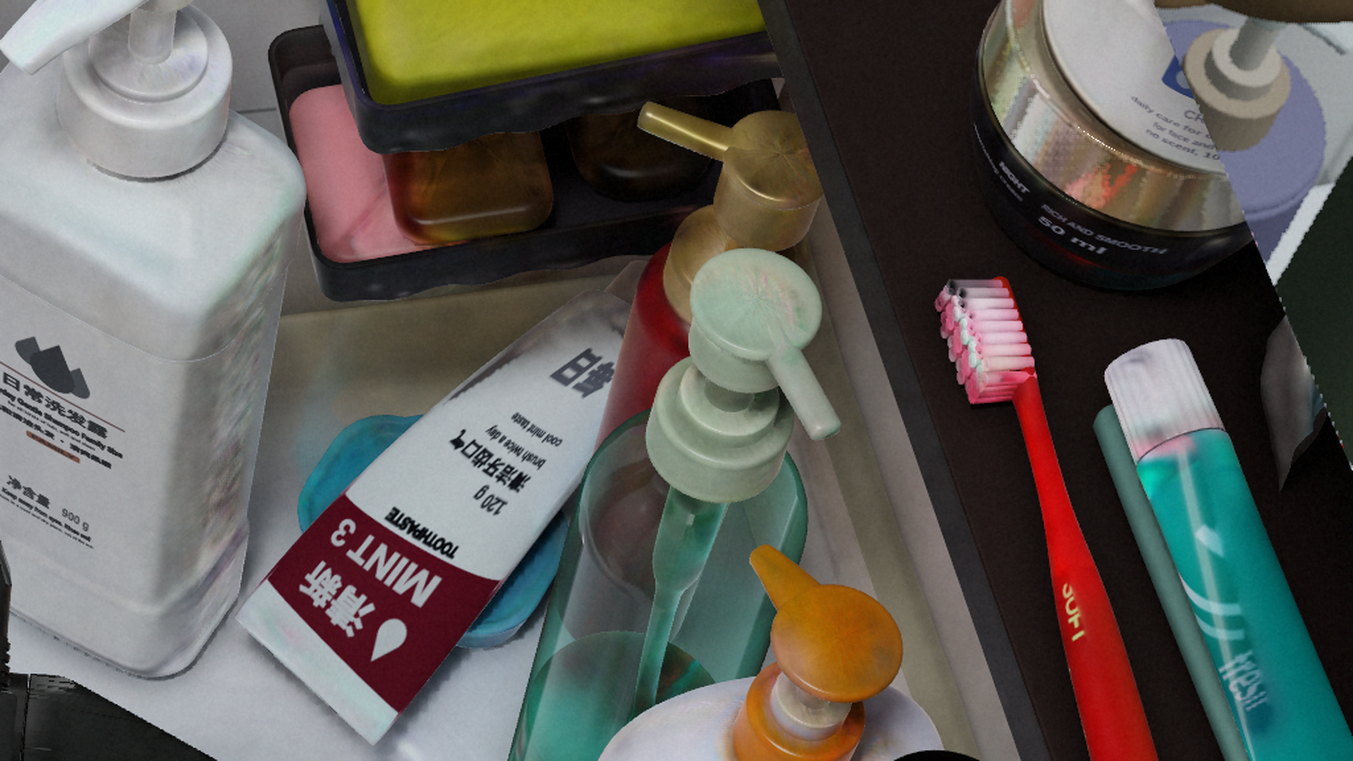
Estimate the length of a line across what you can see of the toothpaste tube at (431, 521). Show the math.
Real size ≈ 15.2 cm
Endpoints: (303, 682), (613, 294)
Size in the image = √((613 − 303)² + (682 − 294)²) = 497 px
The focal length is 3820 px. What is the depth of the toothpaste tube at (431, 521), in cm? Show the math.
Distance = focal length × real size ÷ size in the image = 3820 × 15.2 ÷ 497 = 116.8 cm
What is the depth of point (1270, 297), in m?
0.82
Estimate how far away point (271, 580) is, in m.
1.10
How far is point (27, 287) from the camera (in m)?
0.96
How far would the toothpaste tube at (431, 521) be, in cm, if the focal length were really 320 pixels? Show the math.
Distance = focal length × real size ÷ size in the image = 320 × 15.2 ÷ 497 = 9.8 cm
